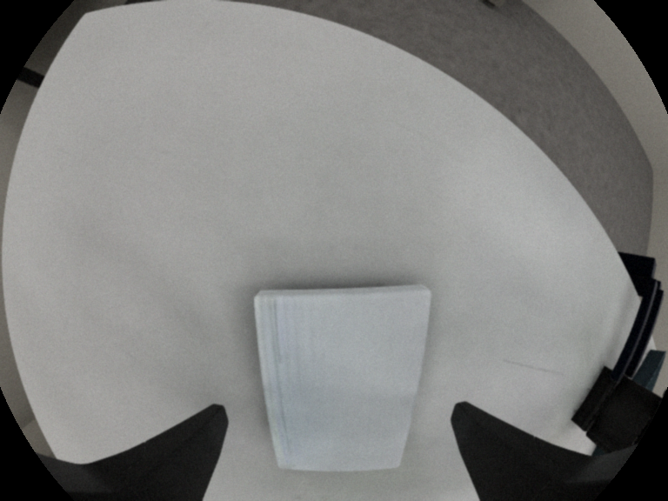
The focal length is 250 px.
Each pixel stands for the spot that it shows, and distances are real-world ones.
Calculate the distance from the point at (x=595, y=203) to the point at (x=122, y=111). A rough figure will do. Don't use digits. one hundred eighty-two centimetres
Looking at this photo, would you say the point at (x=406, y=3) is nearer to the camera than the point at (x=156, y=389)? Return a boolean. false
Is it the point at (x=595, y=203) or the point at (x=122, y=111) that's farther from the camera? the point at (x=595, y=203)
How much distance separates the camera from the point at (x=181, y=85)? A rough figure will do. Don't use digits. eight centimetres
